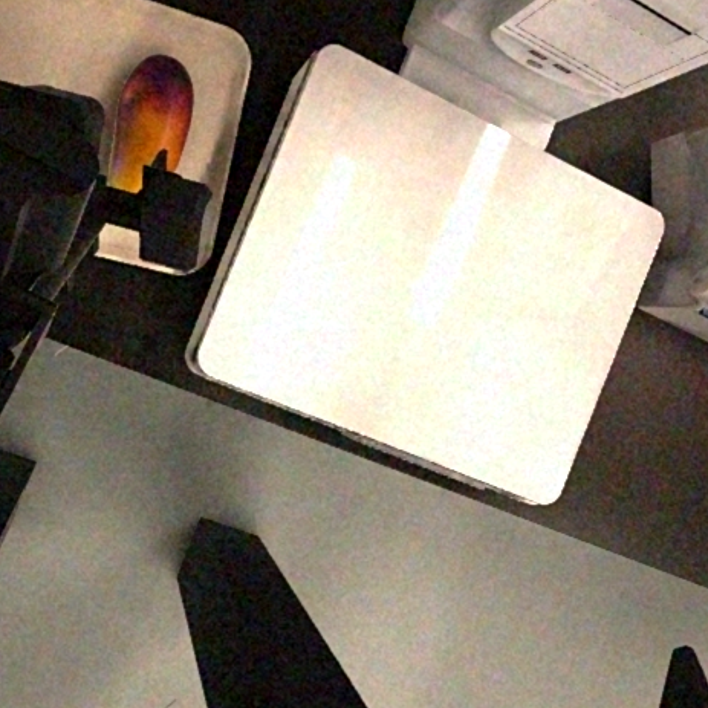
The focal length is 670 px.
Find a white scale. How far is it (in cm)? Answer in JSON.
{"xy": [326, 294], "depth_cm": 55.7}
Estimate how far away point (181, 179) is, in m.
0.43
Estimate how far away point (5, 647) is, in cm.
137.2
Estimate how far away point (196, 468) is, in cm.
144.8
